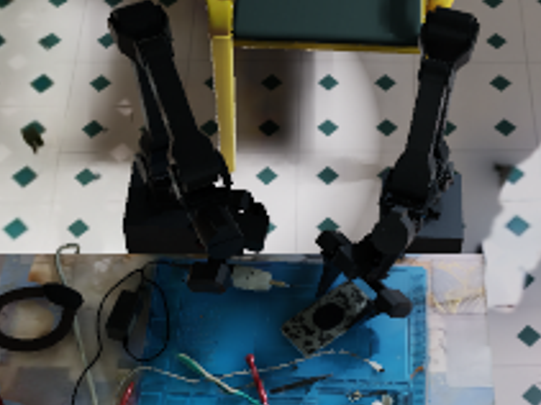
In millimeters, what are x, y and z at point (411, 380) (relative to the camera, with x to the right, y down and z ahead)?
(220, 277, 2006)

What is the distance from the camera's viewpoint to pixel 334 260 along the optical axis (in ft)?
6.547

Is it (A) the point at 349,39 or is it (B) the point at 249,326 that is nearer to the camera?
(B) the point at 249,326

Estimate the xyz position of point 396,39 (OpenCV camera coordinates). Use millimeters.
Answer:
(276, -358, 2810)

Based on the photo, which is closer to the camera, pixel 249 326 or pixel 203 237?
pixel 203 237

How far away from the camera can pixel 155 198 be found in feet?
7.253

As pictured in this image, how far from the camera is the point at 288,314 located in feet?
6.855

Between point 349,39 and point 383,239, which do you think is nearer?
point 383,239

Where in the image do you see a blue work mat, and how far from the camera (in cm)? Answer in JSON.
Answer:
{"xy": [234, 324], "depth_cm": 208.0}

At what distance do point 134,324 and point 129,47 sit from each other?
449mm

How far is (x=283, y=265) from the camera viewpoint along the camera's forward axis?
2144 mm

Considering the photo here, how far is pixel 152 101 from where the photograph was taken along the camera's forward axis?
204.6cm

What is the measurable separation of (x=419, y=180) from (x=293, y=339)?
0.324 meters

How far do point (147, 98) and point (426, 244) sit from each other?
1.776 feet

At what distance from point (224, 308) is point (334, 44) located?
937 mm

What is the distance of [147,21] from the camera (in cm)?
195.1

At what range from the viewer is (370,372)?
201.9 cm

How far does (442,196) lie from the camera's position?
7.325 feet
